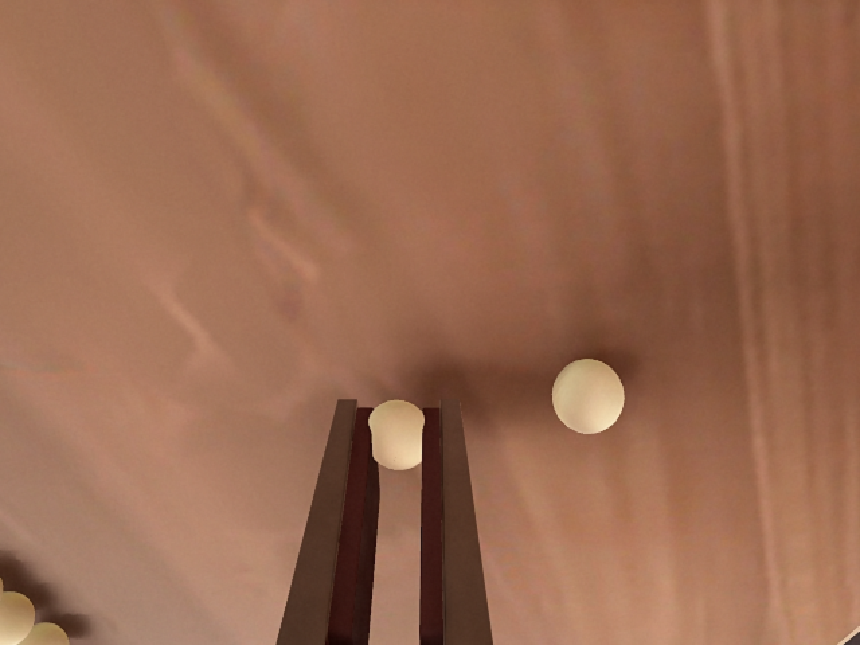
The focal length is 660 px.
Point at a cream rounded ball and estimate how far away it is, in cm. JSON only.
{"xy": [398, 438], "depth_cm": 10.8}
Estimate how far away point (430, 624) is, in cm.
8.2
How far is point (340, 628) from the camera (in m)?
0.08
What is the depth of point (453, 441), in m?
0.11
